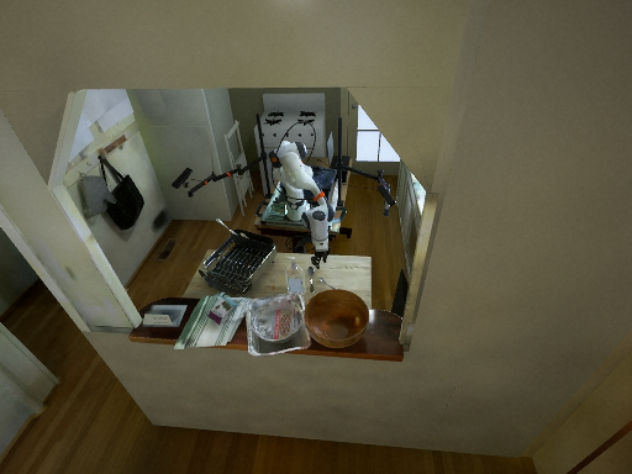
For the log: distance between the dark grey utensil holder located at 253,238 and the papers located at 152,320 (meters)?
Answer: ~0.75 m
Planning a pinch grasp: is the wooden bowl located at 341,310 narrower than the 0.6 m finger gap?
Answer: Yep
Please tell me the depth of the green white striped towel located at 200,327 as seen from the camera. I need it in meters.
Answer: ~1.59 m
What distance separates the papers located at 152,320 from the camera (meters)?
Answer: ~1.64 m
